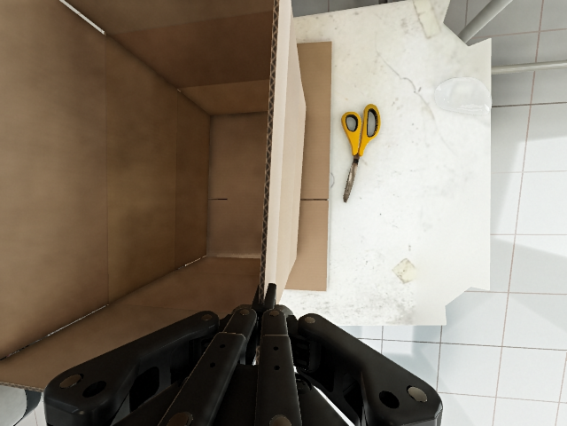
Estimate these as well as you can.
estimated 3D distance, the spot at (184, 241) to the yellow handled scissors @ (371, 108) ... 479 millimeters
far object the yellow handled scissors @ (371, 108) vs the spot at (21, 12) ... the yellow handled scissors @ (371, 108)
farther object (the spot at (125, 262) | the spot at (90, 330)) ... the spot at (125, 262)
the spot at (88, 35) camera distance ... 229 millimeters
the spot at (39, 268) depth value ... 202 millimeters
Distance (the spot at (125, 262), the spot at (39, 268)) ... 95 millimeters
